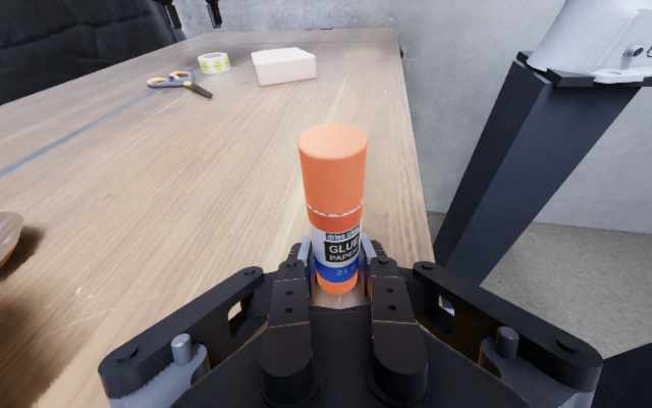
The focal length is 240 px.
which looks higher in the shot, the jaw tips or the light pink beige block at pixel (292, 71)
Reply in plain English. In the shot, the light pink beige block at pixel (292, 71) appears higher than the jaw tips.
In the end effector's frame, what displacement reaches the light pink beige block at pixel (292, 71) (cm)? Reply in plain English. Should be 7.5 cm left, 19.8 cm up and 35.2 cm forward.
